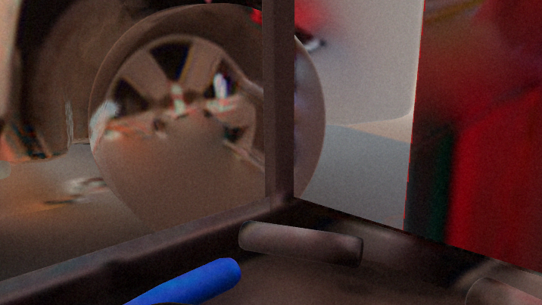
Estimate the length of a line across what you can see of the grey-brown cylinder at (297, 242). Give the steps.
Actual size ≈ 13.4 cm
Edges: (239, 232), (362, 253)
Apparent size = sqrt((362 - 239)^2 + (253 - 232)^2) = 125 px
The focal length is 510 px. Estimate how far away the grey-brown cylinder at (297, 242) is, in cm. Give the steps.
Distance from the camera = focal length * actual size / apparent size = 510 * 13.4 / 125 = 54.7 cm
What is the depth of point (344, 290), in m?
0.481
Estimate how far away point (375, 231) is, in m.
0.528
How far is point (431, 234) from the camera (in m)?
0.623
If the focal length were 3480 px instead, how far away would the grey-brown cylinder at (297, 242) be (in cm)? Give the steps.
Distance from the camera = focal length * actual size / apparent size = 3480 * 13.4 / 125 = 373.1 cm
